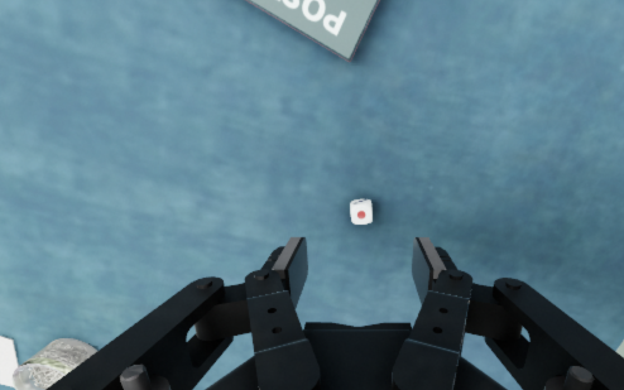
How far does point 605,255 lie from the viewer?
23.0cm

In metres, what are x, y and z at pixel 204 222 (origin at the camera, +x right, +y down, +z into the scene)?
(-0.087, 0.027, 0.287)

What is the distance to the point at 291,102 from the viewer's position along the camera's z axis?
0.25 meters

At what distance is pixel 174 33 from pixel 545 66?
25.9 centimetres

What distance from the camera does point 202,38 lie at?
0.820ft

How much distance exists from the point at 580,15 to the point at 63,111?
37.6cm

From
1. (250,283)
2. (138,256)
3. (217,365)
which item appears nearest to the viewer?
(250,283)

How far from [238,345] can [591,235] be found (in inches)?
13.47

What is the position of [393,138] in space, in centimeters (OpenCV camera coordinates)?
(6.5, -4.2, 24.1)

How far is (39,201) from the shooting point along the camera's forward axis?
0.31m

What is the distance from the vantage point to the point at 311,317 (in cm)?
29.4

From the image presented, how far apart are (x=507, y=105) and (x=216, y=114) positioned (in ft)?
0.71

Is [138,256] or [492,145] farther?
[138,256]

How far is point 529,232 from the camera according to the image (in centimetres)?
23.8

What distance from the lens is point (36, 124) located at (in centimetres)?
28.9

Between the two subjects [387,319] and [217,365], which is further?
[217,365]

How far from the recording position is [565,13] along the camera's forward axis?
0.20 meters
